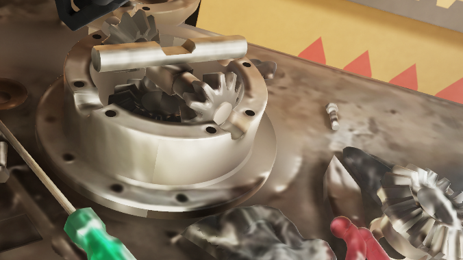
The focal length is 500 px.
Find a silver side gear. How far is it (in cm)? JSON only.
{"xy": [421, 215], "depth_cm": 37.2}
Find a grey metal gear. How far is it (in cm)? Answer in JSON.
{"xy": [222, 99], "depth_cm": 37.2}
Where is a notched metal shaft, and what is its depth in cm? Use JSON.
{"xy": [238, 48], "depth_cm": 41.3}
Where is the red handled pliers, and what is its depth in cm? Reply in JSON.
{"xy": [355, 230], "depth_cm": 39.0}
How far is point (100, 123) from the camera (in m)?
0.355
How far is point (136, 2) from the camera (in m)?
0.554
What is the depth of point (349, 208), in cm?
41.5
